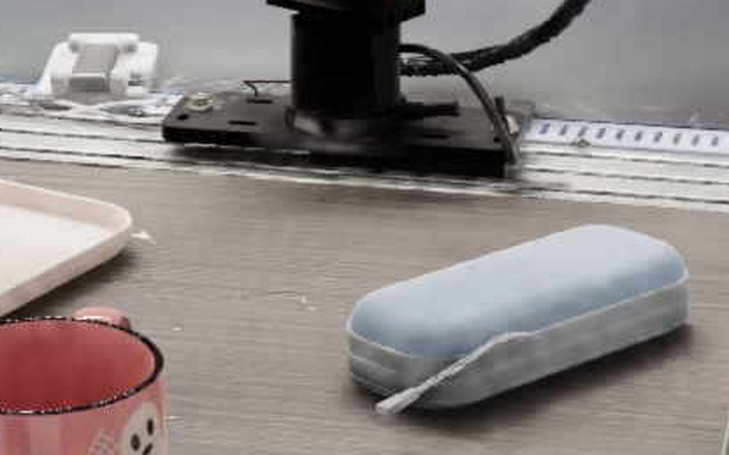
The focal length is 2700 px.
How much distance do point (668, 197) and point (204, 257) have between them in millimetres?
267

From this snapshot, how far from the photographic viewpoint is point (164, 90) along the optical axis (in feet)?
5.40

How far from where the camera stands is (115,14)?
1.80 meters

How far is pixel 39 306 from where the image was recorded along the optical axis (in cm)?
132.9

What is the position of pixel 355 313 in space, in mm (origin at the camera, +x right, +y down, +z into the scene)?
(-4, 39, 1228)

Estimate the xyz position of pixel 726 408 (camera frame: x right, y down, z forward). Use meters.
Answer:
(0.163, 0.082, 1.214)

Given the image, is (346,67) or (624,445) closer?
(624,445)

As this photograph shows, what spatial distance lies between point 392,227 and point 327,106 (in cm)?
10.5

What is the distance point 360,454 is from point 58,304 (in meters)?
0.23

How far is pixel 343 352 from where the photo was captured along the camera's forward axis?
1275mm

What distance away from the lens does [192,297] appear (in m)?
1.34

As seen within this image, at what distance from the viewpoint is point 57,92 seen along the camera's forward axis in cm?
160.7

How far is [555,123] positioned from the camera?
1591 millimetres

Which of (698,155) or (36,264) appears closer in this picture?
(36,264)

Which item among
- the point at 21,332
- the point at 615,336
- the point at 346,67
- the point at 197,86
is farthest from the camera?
the point at 197,86

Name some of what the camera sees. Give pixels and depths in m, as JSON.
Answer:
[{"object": "light blue pencil case", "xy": [543, 310], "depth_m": 1.226}]

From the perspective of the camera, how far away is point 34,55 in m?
1.71

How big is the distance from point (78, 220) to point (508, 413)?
1.022 ft
